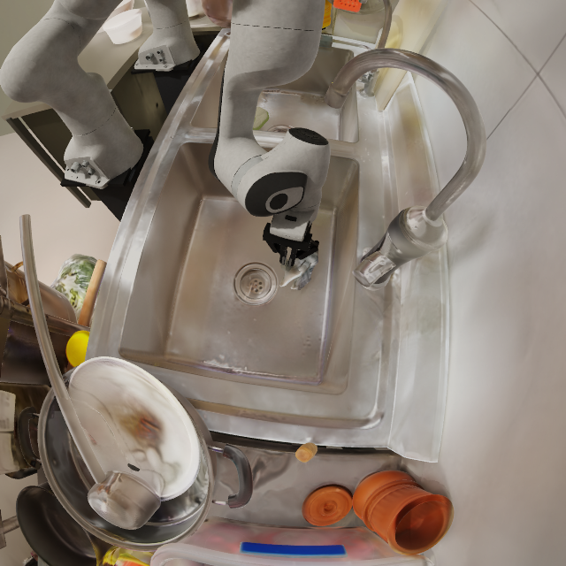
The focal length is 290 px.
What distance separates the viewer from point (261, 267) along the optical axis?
78.4cm

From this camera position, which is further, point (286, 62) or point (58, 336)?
point (58, 336)

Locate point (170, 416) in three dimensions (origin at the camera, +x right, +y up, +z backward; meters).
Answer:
(-0.164, -0.193, -0.376)

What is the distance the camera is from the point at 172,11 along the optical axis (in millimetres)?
520

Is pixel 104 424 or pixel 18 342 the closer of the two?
pixel 104 424

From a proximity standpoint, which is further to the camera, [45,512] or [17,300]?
[17,300]

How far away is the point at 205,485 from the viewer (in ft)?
1.28

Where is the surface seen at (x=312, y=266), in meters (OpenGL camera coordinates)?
(0.075, 0.041, -0.740)

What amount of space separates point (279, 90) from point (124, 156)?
71.8 centimetres

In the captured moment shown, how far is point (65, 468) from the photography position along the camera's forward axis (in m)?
0.34

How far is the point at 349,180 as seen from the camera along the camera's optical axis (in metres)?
0.66

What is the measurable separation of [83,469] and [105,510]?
13.3 cm

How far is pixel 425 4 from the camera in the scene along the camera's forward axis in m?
0.38

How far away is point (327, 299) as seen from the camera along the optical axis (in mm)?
741

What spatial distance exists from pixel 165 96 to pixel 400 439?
45.21 inches

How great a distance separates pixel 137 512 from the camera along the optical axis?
0.964 ft

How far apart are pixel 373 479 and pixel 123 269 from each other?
0.57 meters
